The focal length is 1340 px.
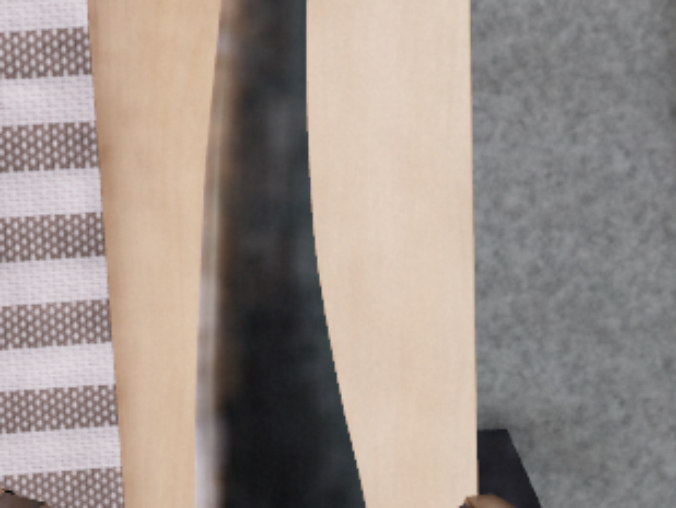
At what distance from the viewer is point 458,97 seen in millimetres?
326

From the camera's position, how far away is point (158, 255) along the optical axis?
0.33 meters

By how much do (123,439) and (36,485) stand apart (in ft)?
0.08

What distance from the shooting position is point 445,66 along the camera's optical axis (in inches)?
12.76

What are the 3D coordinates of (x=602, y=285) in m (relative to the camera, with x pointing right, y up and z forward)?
(0.191, -0.022, 0.989)

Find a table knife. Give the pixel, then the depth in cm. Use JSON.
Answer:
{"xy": [263, 362], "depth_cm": 14.0}

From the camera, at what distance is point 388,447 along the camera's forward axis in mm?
351

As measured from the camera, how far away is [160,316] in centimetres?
33.7

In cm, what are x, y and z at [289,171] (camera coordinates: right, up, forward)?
(-0.6, 1.0, 15.6)

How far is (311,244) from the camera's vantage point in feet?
0.50

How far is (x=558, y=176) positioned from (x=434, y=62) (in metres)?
0.65

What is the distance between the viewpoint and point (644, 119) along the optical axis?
37.66 inches

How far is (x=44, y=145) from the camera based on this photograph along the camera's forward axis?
321 millimetres

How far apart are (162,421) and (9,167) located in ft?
0.25

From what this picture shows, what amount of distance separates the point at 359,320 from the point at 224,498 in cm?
21.2
